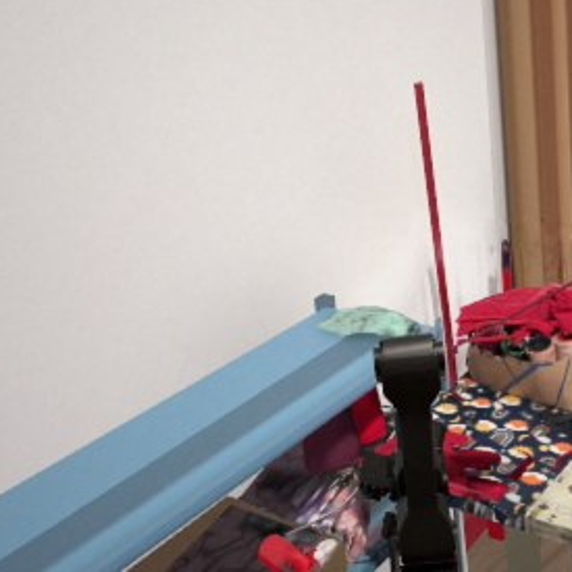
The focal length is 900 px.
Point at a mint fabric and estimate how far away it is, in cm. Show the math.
Position in the image: (392, 319)
Edge pixels: (322, 321), (415, 321)
Size in pixels = 415 - 322 = 93 px
Actual size ≈ 19.1 cm
Distance = focal length * actual size / size in pixels = 900 * 19.1 / 93 = 184.8 cm
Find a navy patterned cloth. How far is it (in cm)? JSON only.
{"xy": [483, 414], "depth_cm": 167.3}
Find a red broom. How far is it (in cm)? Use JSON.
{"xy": [433, 223], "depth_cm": 214.8}
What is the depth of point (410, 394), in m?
1.054
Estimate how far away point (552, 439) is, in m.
1.571
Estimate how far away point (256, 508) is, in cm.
166.9
